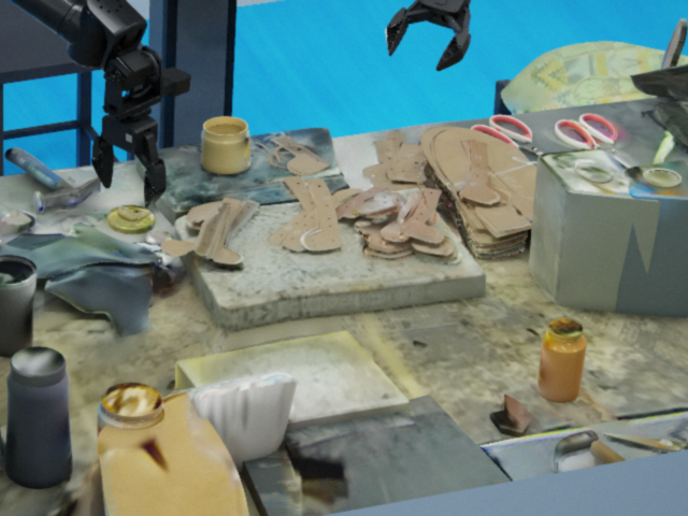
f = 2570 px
distance camera to the dark grey leather sheet located at (x=103, y=271): 4.25 m
deeper object, the surface at (x=28, y=381) vs the hammer located at (x=25, y=160): the hammer located at (x=25, y=160)
lens-to-square container located at (x=671, y=246) distance: 4.21 m
the surface at (x=657, y=262) depth: 4.23 m
the surface at (x=599, y=203) depth (from camera): 4.18 m
depth reading for the surface at (x=534, y=117): 4.85 m
the surface at (x=192, y=203) camera depth: 4.44 m
the surface at (x=163, y=284) range from camera: 4.28 m
